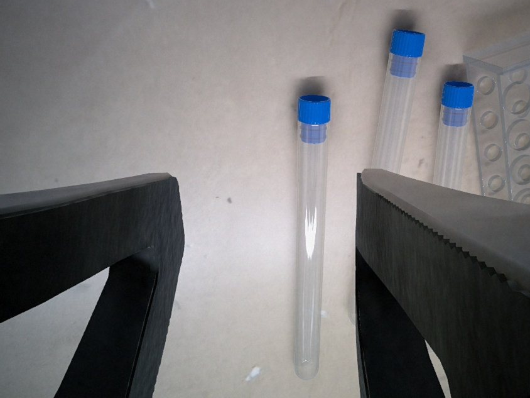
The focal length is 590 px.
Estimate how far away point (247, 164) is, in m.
0.28
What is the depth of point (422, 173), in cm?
31.4
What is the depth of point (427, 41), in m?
0.29
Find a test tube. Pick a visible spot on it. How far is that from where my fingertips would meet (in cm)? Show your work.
Where the fingertips would meet: pixel (270, 217), depth ≈ 9.3 cm
Test tube: pixel (458, 131), depth ≈ 29.4 cm
Ahead = object depth - fingertip depth = 29.4 - 9.3 = 20.1 cm
Right of the fingertips ≈ 7.7 cm
Down from the fingertips ≈ -3.6 cm
Total distance = sqrt(ahead^2 + right^2 + down^2) = sqrt(20.1^2 + 7.7^2 + (-3.6)^2) = 21.8 cm
